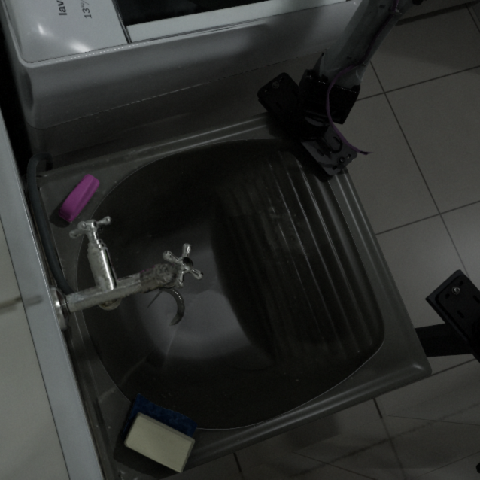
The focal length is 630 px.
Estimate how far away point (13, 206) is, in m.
0.525
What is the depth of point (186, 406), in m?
1.061
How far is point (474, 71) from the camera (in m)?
2.240
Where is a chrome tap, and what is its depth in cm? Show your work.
Pixel: (101, 263)
Edges: (93, 236), (119, 303)
Apparent size = √((119 - 93)² + (303 - 236)²) = 72 px
Physical size ≈ 9.3 cm
Distance from the camera = focal length × physical size / apparent size = 630 × 9.3 / 72 = 81.4 cm
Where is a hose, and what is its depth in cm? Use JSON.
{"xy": [33, 159], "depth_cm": 105.9}
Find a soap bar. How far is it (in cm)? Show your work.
Pixel: (139, 435)
Edges: (130, 427), (188, 456)
Apparent size = √((188 - 130)² + (456 - 427)²) = 65 px
Physical size ≈ 9.4 cm
Distance from the camera = focal length × physical size / apparent size = 630 × 9.4 / 65 = 91.1 cm
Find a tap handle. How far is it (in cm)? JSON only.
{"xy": [90, 224], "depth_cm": 78.8}
